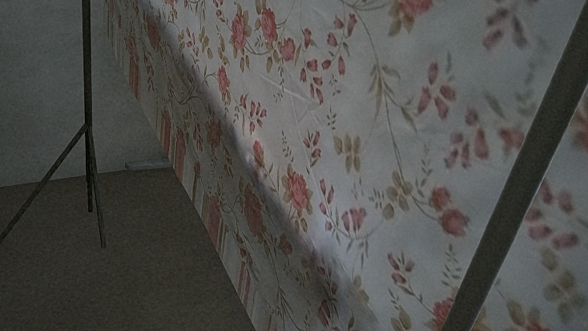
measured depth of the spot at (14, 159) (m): 2.22
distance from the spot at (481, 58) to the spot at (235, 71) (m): 0.58
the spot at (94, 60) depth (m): 2.13
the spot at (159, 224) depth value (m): 2.24
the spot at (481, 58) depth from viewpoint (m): 0.65
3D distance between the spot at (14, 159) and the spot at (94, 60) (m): 0.42
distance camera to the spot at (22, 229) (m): 2.12
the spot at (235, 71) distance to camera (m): 1.16
